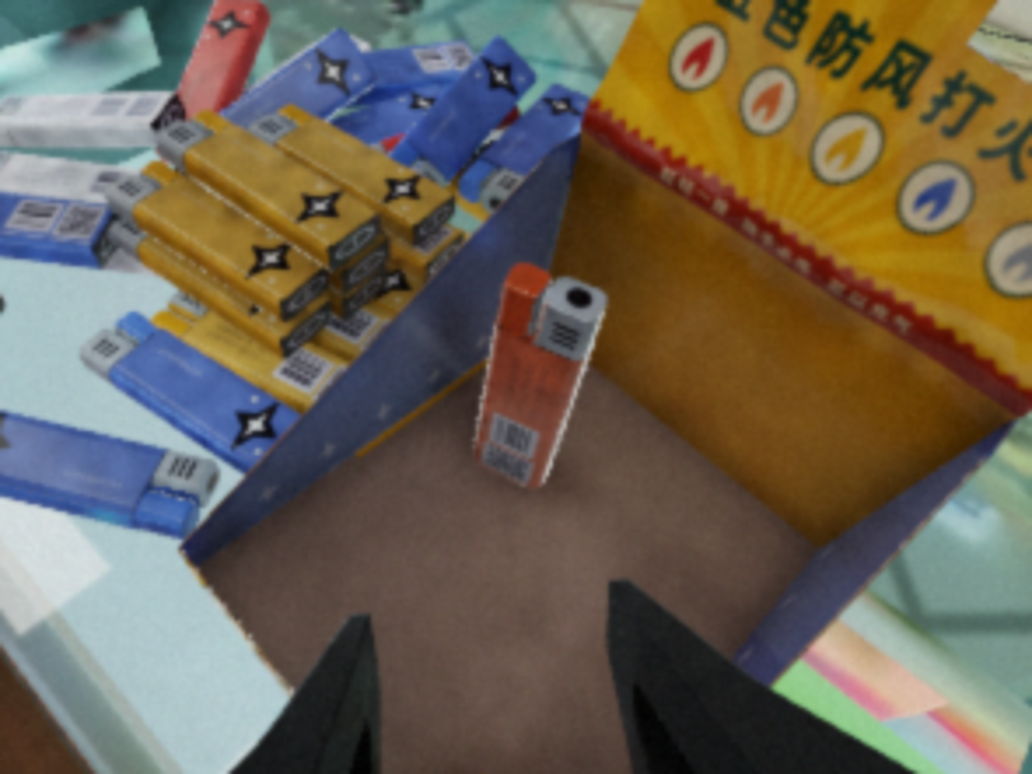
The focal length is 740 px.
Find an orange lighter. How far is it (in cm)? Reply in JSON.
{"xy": [516, 450], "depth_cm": 22.3}
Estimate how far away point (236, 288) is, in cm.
24.0
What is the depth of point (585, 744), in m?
0.195
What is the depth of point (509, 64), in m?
0.309
